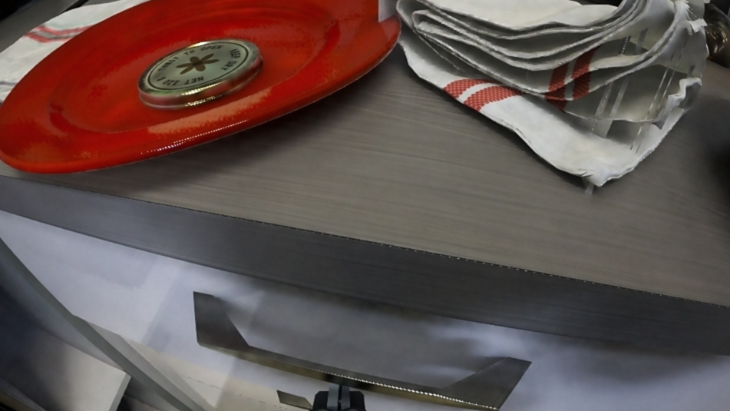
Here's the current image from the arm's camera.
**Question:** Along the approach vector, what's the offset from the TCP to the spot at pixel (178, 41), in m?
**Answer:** About 0.047 m.

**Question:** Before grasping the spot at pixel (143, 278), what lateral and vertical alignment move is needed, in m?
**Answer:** 0.118 m to the left; 0.058 m up.

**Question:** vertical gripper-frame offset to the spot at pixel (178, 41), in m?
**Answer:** 0.225 m up.

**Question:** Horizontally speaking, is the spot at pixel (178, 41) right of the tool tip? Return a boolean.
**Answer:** False

